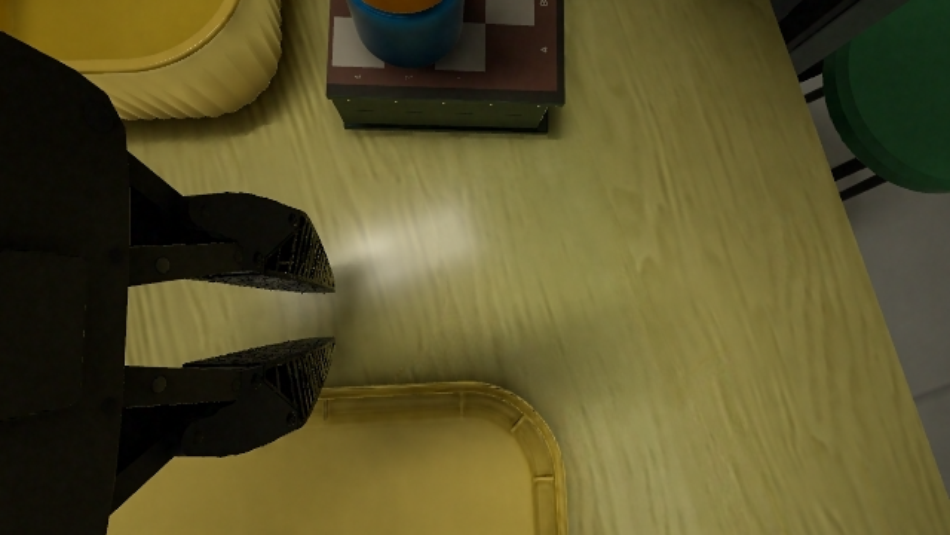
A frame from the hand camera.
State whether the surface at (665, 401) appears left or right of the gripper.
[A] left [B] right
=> [B] right
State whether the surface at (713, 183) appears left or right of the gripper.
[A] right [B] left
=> [A] right
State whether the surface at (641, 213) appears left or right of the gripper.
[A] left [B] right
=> [B] right
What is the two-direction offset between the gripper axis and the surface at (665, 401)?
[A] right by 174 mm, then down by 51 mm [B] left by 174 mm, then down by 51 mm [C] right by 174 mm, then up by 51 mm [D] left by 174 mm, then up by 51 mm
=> [A] right by 174 mm, then down by 51 mm
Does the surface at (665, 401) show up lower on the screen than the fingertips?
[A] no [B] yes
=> [B] yes
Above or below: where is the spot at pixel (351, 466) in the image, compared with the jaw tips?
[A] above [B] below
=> [B] below
